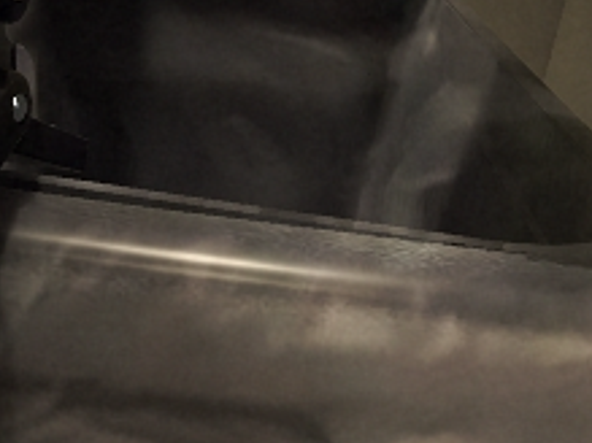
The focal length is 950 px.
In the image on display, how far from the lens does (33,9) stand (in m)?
0.608

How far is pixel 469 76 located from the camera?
1.304ft

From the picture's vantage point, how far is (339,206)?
2.262 feet

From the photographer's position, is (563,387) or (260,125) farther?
(260,125)

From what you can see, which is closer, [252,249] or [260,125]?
[252,249]

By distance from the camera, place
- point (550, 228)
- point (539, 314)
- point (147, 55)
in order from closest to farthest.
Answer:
point (539, 314) < point (550, 228) < point (147, 55)

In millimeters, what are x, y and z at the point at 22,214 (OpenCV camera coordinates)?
(-47, -1, 161)

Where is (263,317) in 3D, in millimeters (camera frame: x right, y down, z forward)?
(-5, 16, 159)

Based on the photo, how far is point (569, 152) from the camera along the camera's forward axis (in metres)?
0.258

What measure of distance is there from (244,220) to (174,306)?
23mm

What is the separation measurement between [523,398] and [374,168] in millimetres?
465

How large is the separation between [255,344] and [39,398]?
0.039 meters

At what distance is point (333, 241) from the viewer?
0.168m

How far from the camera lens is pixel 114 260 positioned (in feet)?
0.521

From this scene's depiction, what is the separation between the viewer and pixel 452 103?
0.419m

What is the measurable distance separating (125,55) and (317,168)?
0.156m

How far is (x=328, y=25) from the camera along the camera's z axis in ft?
2.158

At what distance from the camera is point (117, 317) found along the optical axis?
0.519 feet

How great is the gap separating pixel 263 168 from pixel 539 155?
0.418m

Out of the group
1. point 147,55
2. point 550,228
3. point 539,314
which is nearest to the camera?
point 539,314

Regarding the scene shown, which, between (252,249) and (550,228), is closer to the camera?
(252,249)

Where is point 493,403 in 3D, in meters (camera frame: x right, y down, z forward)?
(0.034, 0.031, 0.162)
